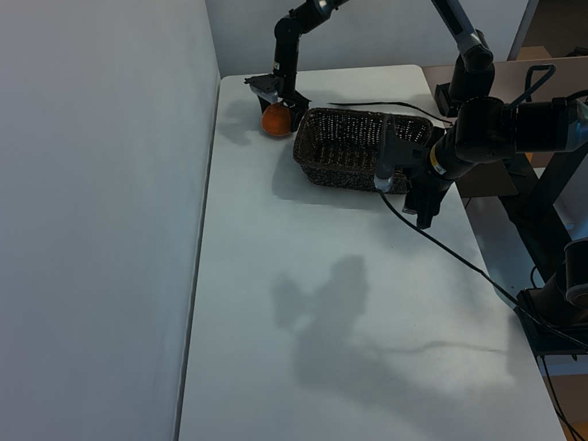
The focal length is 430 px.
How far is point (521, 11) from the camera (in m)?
1.23
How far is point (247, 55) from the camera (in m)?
1.30
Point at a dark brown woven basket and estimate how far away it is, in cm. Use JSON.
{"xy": [352, 176], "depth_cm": 92.6}
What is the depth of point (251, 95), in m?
1.23
